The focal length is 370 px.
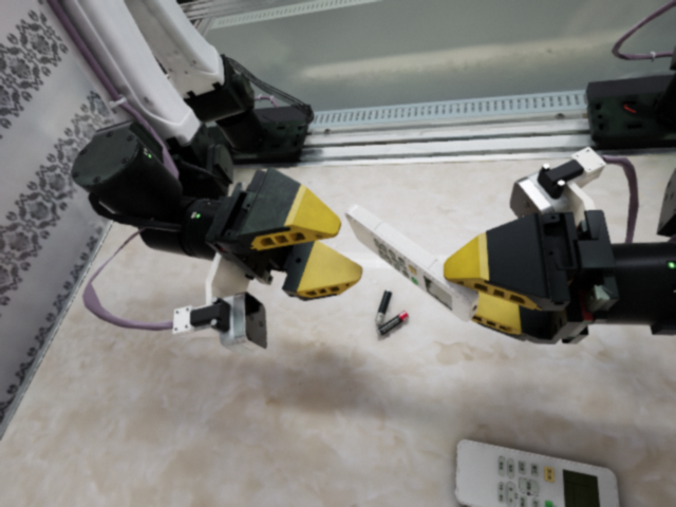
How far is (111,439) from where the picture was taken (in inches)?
18.40

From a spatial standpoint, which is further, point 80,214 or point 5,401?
point 80,214

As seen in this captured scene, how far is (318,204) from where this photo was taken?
0.26 m

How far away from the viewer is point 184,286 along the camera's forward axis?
1.818ft

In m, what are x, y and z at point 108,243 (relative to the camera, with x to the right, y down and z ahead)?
(-0.396, -0.017, 0.640)

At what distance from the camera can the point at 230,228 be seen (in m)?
0.27

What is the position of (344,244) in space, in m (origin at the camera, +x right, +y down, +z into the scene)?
(0.010, -0.013, 0.519)

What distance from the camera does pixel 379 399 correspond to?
16.19 inches

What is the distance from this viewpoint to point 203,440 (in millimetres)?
438

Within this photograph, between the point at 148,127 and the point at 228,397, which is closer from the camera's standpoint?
the point at 148,127

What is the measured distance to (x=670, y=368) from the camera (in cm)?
35.9

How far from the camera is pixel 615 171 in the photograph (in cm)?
47.0

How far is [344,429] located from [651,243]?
0.32m

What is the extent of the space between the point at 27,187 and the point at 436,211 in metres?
0.65

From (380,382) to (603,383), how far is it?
0.22 m

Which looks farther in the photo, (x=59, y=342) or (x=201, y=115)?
(x=59, y=342)

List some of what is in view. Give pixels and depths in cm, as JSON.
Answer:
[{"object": "white remote control", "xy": [423, 274], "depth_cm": 28.1}]

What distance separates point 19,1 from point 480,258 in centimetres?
78.6
